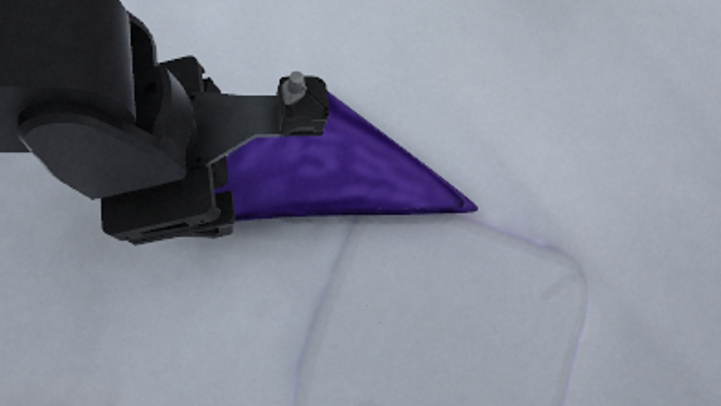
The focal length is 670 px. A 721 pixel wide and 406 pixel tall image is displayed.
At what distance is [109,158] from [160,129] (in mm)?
29

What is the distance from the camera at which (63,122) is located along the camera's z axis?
290mm

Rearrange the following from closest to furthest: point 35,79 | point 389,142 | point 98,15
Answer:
point 35,79 → point 98,15 → point 389,142

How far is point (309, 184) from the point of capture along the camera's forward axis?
0.500 metres

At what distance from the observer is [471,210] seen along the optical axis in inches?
21.10

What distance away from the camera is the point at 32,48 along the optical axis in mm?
286

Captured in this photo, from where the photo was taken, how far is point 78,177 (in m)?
0.337

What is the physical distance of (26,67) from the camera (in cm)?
28.2

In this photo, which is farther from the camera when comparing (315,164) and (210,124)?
(315,164)

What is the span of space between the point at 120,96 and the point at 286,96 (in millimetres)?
93

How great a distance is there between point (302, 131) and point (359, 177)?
0.429 feet

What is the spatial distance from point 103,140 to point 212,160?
7.7cm

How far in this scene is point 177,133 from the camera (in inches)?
13.83

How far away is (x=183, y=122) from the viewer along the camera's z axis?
1.163ft

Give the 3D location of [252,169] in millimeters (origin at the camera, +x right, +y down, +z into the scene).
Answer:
(-79, -24, 503)

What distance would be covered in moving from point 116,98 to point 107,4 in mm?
48

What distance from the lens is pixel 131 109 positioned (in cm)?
30.8

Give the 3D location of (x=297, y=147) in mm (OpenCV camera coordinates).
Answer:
(-48, -42, 519)

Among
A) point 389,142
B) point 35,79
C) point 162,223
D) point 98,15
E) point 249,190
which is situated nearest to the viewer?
point 35,79

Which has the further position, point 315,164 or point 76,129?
point 315,164

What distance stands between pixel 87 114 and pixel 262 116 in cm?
10.9

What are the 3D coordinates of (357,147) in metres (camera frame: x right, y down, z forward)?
(-0.001, -0.042, 0.525)
